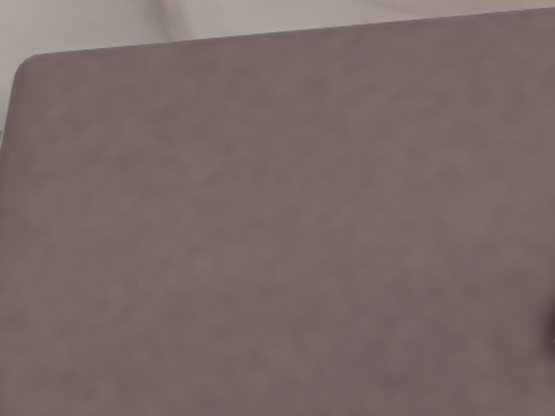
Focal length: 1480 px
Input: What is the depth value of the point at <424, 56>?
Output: 535 millimeters
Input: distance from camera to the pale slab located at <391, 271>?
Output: 491 millimeters
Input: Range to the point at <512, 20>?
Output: 534 millimeters
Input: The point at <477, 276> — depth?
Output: 482 millimeters
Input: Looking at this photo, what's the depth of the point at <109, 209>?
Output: 532 millimeters
